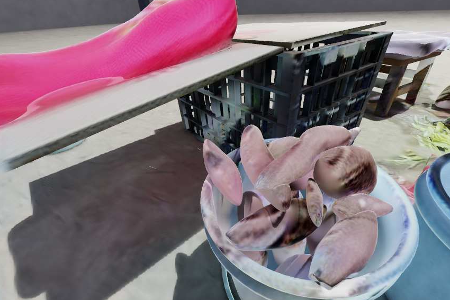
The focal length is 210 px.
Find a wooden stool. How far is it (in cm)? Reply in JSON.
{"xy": [412, 43], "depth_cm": 63.2}
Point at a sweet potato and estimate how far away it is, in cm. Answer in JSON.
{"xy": [349, 177], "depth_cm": 17.7}
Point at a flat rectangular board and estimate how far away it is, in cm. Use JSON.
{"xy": [65, 117], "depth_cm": 18.8}
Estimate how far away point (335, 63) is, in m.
0.380
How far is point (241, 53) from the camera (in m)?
0.273
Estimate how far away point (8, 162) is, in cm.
14.3
